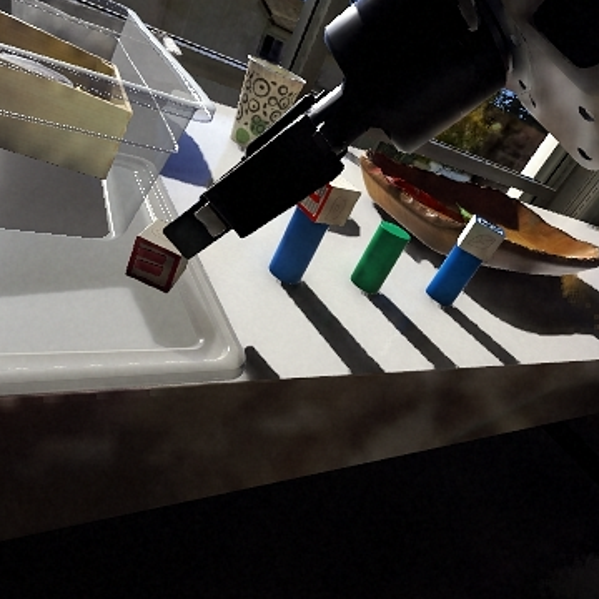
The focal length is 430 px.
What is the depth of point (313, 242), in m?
0.333
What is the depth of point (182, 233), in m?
0.231
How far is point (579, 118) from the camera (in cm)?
15.5
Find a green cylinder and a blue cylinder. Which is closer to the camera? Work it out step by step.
Green cylinder: at (378, 267), depth ≈ 38.0 cm
Blue cylinder: at (301, 238), depth ≈ 33.1 cm
Compare the depths: 33.1 < 38.0
Closer: blue cylinder
